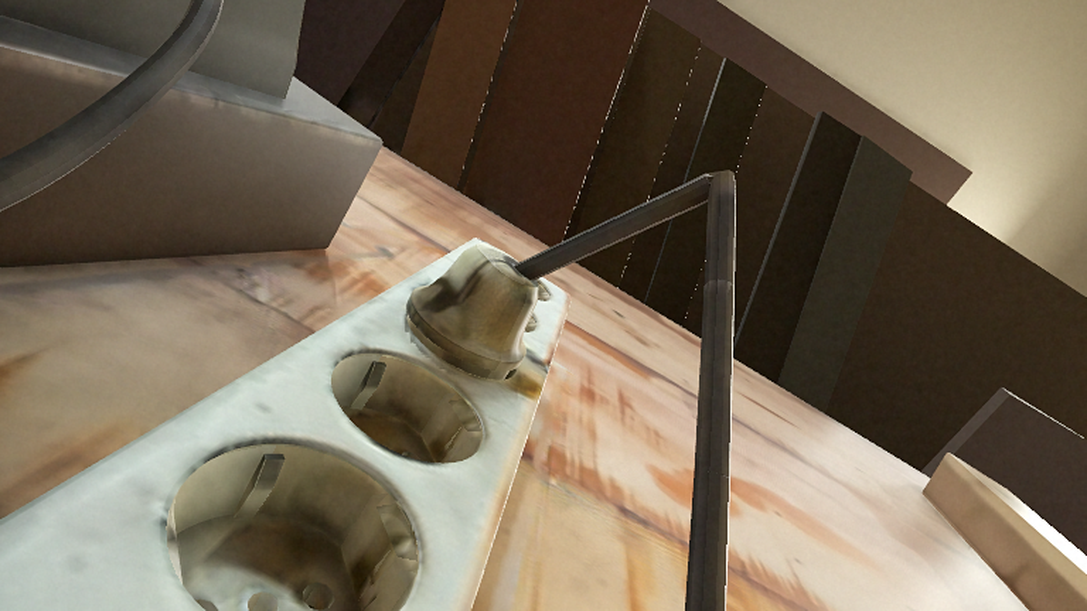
The power plug width?
(a) 1.7 cm
(b) 3.3 cm
(b)
I'd like the distance from the camera to the power plug.
(a) 32.5 cm
(b) 11.5 cm
(c) 23.0 cm
(d) 16.3 cm
(d)
Tell me which of the pale beam and the dark grey power cord seen at x=708, y=511 is more distant from the lens.
(a) the dark grey power cord
(b) the pale beam
(b)
